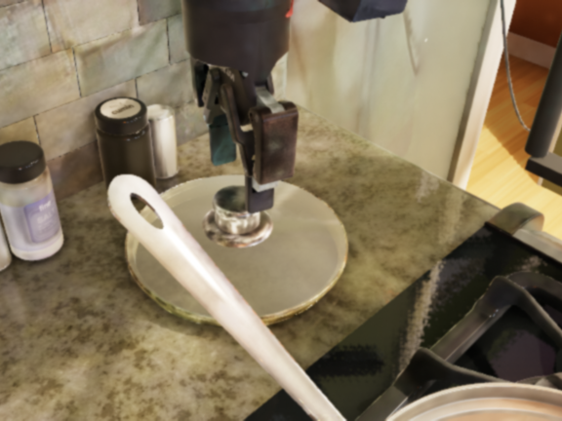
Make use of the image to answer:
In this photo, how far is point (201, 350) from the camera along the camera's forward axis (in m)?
0.500

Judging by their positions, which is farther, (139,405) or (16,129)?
(16,129)

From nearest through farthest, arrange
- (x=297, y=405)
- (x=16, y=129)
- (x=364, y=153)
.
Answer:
(x=297, y=405) < (x=16, y=129) < (x=364, y=153)

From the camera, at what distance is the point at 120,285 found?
550 mm

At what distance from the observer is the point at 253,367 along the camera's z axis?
1.605 feet

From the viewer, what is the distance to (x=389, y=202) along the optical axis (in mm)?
655

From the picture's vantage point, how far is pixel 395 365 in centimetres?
49.2

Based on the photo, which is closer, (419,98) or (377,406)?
(377,406)

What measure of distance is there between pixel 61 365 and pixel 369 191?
337 millimetres

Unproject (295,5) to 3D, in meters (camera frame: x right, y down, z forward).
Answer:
(0.016, -0.237, 0.763)

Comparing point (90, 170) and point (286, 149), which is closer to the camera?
point (286, 149)

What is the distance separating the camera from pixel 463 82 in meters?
1.187

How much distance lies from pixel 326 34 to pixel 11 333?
52.5cm

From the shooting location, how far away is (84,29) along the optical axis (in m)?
0.568

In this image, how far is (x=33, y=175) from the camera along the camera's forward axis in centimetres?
51.9

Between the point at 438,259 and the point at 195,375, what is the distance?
24.3 cm

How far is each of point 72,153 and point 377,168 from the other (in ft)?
1.011

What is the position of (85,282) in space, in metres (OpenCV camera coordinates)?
(-0.163, 0.060, 0.551)

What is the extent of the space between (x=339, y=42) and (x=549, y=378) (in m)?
0.537

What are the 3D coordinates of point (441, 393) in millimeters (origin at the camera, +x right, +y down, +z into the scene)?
(73, 83, 299)

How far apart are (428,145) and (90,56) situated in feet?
2.492

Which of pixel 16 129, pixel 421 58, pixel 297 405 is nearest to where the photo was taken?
pixel 297 405

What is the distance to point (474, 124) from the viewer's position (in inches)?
50.04
